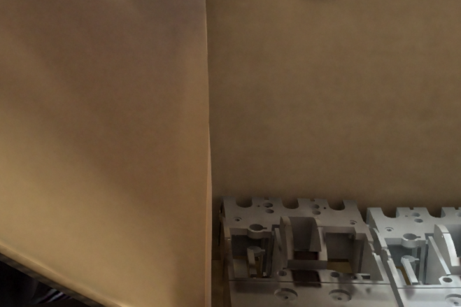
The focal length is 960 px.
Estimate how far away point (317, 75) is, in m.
0.495
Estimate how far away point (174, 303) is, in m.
0.194
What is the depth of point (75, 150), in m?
0.217
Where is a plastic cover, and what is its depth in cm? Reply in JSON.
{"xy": [294, 268], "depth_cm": 44.9}
